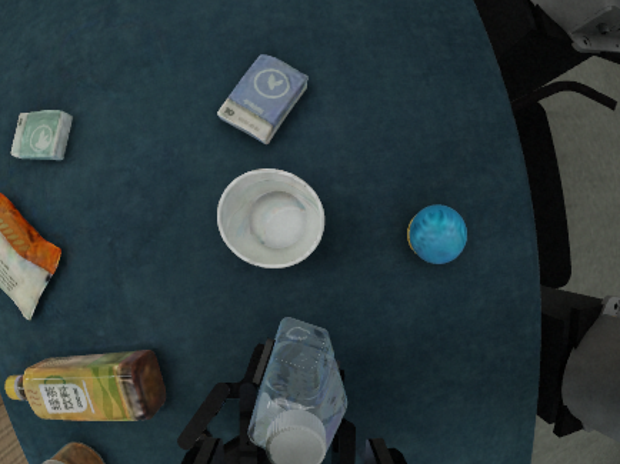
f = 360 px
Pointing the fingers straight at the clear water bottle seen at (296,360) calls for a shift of 0.001 m right and 0.021 m up.
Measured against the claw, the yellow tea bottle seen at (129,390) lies left.
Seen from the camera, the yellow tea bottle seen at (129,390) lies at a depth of 0.274 m.
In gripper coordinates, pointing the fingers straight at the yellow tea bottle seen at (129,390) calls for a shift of 0.148 m left and 0.038 m down.
